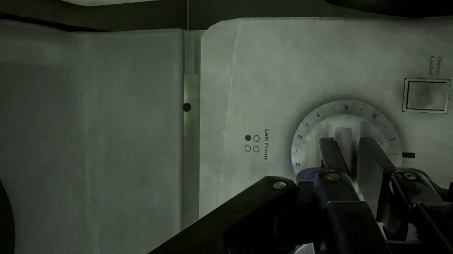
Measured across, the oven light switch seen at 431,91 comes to 0.017 m.
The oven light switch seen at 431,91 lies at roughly 0.177 m from the camera.
